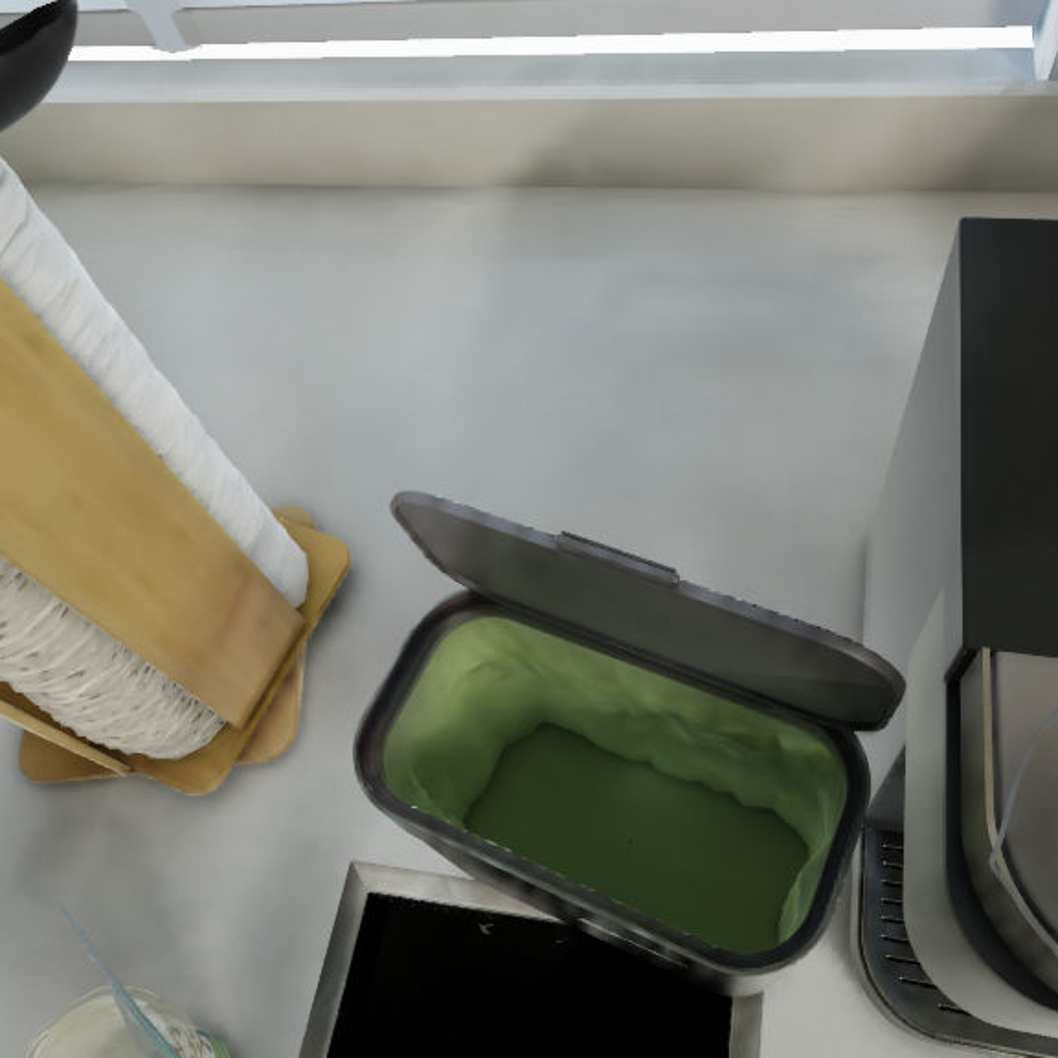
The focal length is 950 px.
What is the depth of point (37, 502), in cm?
47.8
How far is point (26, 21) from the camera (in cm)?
44.0
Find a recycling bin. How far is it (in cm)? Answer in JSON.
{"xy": [660, 737], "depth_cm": 60.4}
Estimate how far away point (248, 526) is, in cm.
66.8
